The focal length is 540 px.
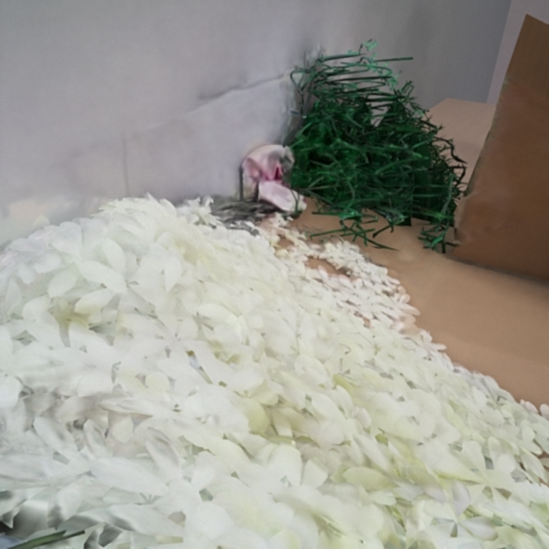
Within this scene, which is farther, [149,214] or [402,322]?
[402,322]

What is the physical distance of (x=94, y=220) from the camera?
0.645 ft

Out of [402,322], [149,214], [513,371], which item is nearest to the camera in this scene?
[149,214]

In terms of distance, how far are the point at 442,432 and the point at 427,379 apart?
0.030m

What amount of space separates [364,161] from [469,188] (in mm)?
156

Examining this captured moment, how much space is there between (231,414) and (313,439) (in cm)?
3.6

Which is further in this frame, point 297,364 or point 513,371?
point 513,371

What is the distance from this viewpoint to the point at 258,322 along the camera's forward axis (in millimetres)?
220

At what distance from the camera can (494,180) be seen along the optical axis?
0.474 metres

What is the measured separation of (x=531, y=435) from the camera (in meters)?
0.282

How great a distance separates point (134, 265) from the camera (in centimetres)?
20.3

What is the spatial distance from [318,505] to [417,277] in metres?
0.367

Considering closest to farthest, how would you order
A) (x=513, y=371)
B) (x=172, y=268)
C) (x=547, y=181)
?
1. (x=172, y=268)
2. (x=513, y=371)
3. (x=547, y=181)

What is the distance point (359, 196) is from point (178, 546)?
504mm

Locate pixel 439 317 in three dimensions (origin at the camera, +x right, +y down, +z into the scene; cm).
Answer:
(13.1, 3.4, 43.0)

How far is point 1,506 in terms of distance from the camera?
0.460 ft

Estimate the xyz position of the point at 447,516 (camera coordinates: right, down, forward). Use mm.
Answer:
(52, 72, 162)

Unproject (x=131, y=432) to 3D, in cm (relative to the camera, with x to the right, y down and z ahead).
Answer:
(-4.3, 4.8, 16.5)

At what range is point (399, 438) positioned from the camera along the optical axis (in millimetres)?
229

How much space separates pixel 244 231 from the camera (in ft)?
1.485

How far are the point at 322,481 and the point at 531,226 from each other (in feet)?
1.308

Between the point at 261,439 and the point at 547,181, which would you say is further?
the point at 547,181

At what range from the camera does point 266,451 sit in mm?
159
